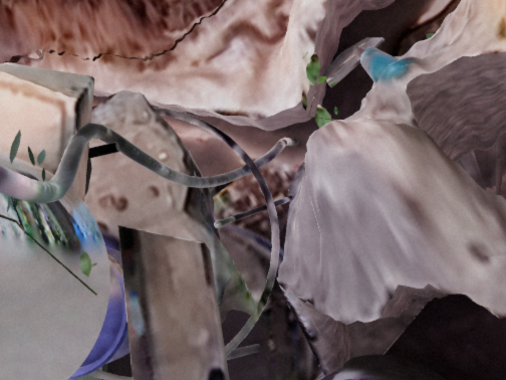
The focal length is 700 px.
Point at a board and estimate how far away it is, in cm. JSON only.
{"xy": [163, 378], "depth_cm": 35.5}
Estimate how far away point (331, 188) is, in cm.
46.2
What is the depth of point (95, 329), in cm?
33.0
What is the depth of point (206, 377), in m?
0.353
